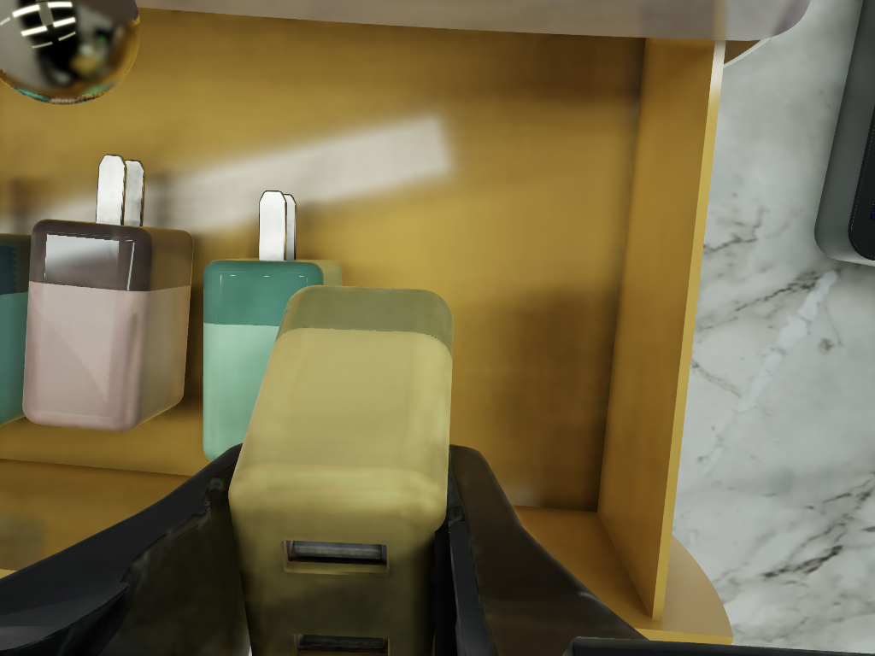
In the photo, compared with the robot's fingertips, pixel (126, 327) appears higher.
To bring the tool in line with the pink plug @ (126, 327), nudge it left.
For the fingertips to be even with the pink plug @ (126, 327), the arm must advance 4.8 centimeters.
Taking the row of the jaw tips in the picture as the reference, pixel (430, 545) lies below it.
